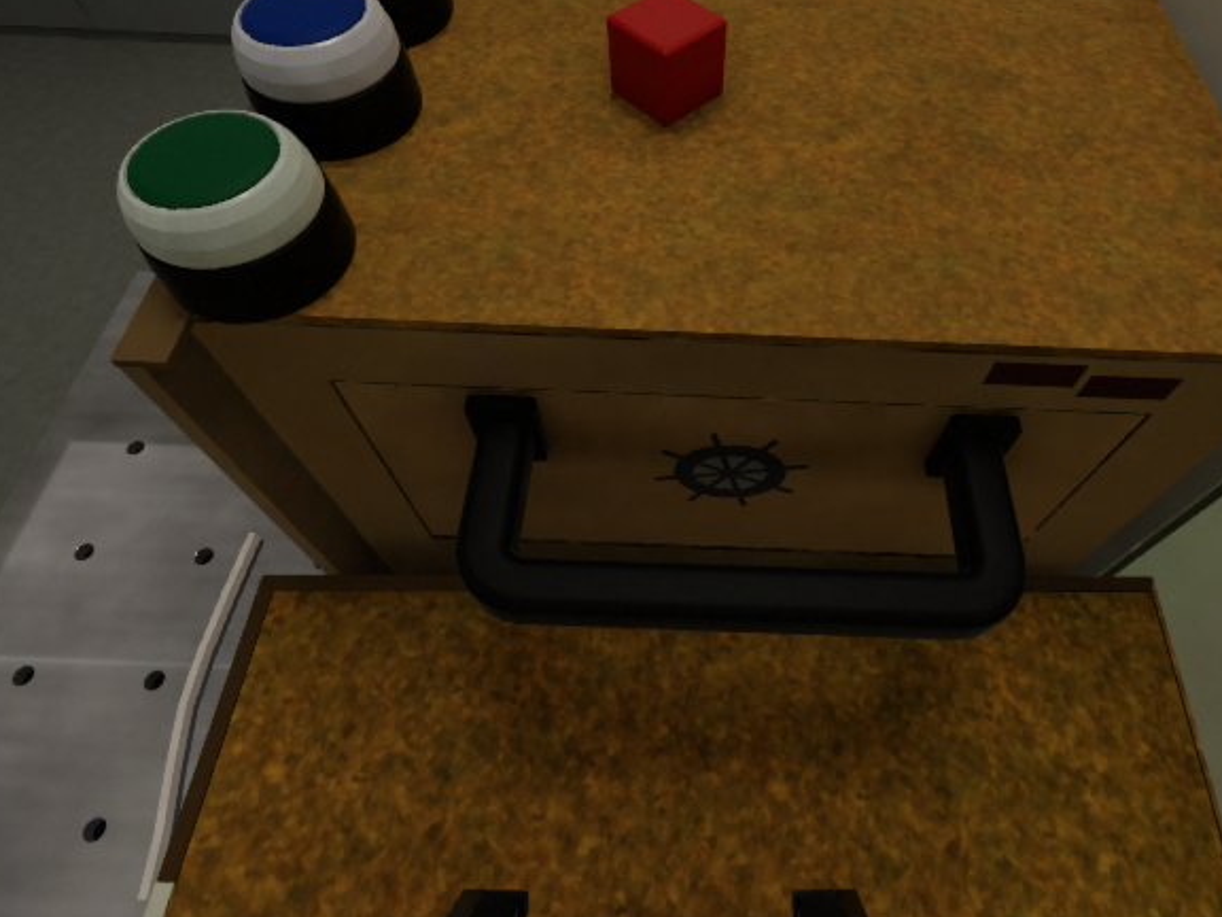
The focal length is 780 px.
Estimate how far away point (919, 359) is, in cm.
28.1
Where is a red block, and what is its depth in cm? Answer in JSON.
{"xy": [667, 24], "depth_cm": 31.1}
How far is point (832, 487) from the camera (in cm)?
36.8
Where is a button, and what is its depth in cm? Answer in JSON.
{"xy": [247, 272], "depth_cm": 24.9}
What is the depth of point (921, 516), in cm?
39.3
